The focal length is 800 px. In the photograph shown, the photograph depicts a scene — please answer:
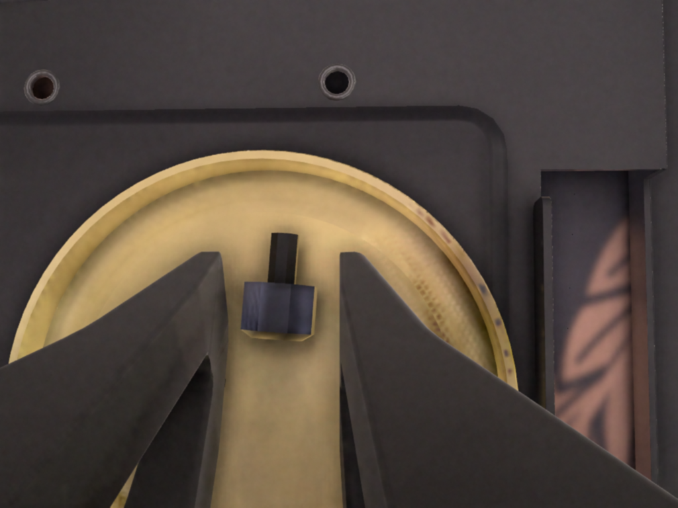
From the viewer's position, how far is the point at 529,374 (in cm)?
11.5

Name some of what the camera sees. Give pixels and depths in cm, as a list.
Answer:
- thumbscrew (289, 313): 10.5 cm

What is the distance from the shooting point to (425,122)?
117 millimetres

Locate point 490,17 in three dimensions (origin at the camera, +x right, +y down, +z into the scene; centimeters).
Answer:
(2.3, -3.6, 12.0)

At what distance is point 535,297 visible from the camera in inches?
4.53

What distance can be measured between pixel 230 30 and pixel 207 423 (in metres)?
0.061

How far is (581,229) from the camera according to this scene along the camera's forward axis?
133mm

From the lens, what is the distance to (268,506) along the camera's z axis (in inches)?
4.43

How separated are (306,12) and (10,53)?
0.154 feet

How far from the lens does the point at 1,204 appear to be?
12.1 cm

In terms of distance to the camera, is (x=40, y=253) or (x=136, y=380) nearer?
(x=136, y=380)

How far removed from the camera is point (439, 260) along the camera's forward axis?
11.5cm

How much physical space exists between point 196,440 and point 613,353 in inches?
2.85

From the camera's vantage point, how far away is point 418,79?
12.0 centimetres

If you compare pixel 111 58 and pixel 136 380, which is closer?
pixel 136 380

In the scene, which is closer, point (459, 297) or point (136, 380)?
point (136, 380)

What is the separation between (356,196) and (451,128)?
17 millimetres

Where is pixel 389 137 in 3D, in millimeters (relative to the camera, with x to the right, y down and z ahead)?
(7, -17, 118)
